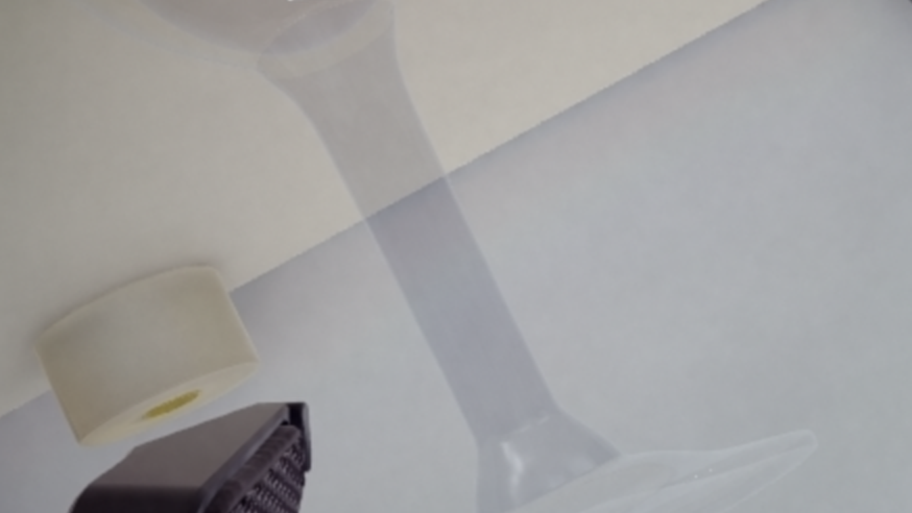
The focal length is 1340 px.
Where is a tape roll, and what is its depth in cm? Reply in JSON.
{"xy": [140, 349], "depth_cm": 62.4}
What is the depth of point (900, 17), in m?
0.701
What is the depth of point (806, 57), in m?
0.709
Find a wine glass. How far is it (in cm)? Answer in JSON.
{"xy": [328, 28], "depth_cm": 17.7}
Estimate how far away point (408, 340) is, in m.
0.745
